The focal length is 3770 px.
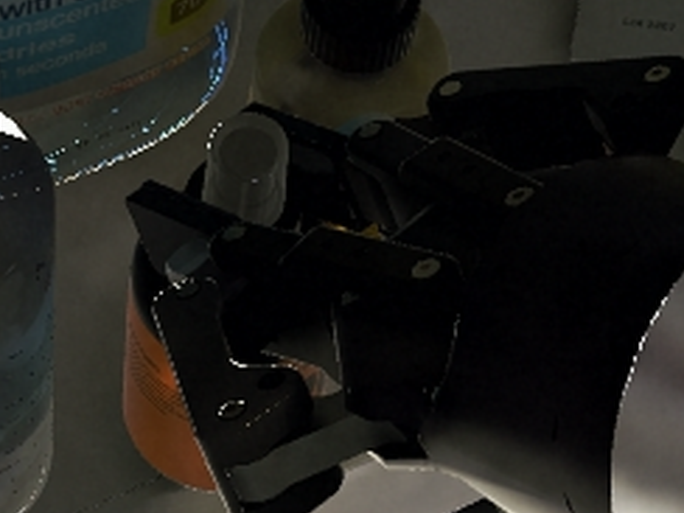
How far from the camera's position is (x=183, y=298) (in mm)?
758

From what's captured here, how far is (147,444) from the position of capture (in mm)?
875

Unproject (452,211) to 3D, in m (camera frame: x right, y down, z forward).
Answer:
(0.022, -0.009, 0.756)

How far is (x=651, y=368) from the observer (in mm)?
650

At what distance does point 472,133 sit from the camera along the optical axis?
789mm

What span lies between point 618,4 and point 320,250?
9.79 inches

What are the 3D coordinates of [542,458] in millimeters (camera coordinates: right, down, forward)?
(36, 37, 683)

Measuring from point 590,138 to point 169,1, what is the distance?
0.138 metres

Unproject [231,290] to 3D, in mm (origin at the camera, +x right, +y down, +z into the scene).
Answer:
(-22, 7, 766)

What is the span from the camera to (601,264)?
2.225 ft

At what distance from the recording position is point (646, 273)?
0.670 metres

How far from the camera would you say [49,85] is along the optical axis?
0.896m

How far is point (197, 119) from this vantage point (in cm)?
96.3

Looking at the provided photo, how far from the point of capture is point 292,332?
768 mm
